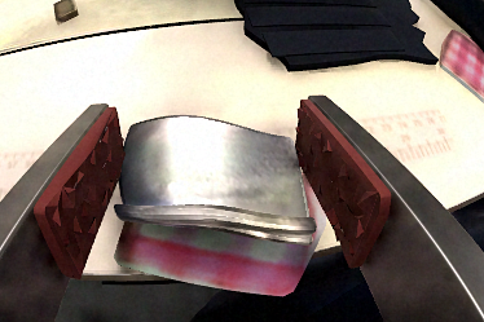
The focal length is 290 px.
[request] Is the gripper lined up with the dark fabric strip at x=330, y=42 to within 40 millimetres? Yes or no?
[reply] No
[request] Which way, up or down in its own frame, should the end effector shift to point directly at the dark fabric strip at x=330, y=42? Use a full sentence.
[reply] In the end effector's frame, pointing straight at the dark fabric strip at x=330, y=42 requires the gripper to move up.
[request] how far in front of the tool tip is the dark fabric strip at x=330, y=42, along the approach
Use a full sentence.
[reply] To be level with the dark fabric strip at x=330, y=42, the gripper must still advance 65 millimetres.
